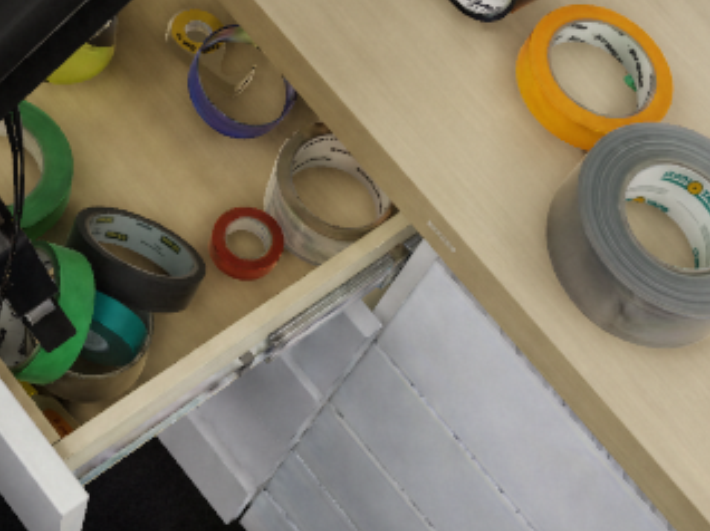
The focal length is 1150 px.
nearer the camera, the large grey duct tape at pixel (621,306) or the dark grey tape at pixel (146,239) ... The large grey duct tape
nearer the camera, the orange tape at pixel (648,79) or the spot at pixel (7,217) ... The spot at pixel (7,217)
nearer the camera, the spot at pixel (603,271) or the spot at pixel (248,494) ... The spot at pixel (603,271)
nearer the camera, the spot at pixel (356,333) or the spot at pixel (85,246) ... The spot at pixel (85,246)
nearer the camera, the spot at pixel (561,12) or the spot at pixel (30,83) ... The spot at pixel (30,83)
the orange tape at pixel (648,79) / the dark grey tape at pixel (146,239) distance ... 37.2cm
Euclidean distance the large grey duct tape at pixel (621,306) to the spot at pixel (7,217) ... 36.4cm
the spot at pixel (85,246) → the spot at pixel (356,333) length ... 24.5cm
